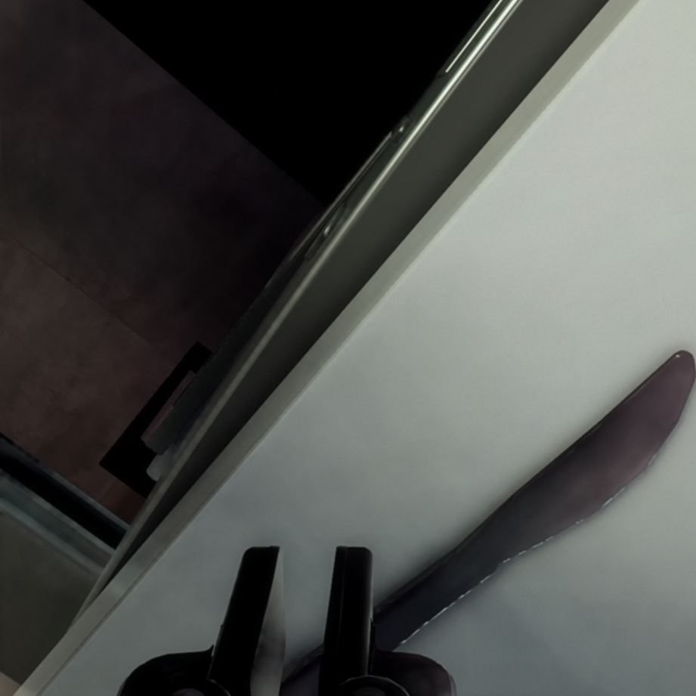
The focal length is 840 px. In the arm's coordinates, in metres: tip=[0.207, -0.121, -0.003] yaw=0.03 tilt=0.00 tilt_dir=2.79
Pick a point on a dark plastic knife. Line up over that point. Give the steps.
Dark plastic knife: at (633, 420)
Going straight down, the gripper lands at: (327, 483)
Gap right in the image ≈ 0.069 m
Gap up in the image ≈ 0.017 m
Image right, in the arm's axes = (cos(yaw), sin(yaw)) = (cos(0.03), sin(0.03)) = (1.000, 0.030)
Image up, in the arm's axes = (-sin(yaw), cos(yaw)) = (-0.030, 1.000)
Move = gap right * image right + gap up * image up = 0.069 * (1.000, 0.030) + 0.017 * (-0.030, 1.000) = (0.068, 0.019) m
Target = tip + move = (0.207, -0.121) + (0.068, 0.019) = (0.275, -0.102) m
Distance to move = sqrt(0.068^2 + 0.019^2) = 0.071 m
Lined up to begin with (within 0.02 m)? 0.071 >= 0.02, so no
